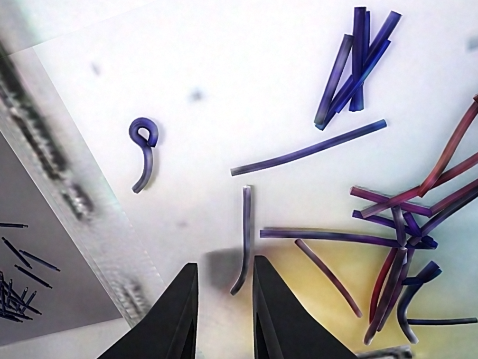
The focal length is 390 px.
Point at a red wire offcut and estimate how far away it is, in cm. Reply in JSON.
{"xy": [441, 162], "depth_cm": 9.5}
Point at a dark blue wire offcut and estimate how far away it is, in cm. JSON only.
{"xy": [356, 69], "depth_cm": 8.5}
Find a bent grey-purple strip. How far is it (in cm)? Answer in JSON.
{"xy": [247, 258], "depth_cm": 11.2}
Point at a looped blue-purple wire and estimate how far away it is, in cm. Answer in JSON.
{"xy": [149, 160], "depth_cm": 9.8}
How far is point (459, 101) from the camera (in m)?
0.091
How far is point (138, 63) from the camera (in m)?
0.089
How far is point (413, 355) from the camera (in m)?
0.134
